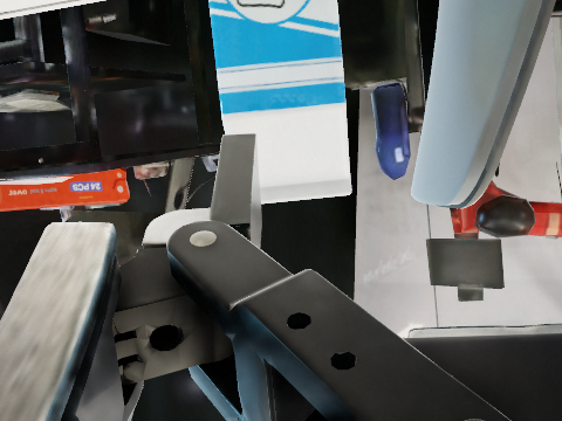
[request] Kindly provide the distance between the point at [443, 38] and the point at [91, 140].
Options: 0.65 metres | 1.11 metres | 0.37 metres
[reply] 0.65 metres
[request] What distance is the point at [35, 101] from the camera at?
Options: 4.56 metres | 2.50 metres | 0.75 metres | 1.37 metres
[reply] 1.37 metres
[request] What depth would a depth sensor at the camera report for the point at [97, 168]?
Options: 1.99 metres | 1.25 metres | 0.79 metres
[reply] 1.25 metres
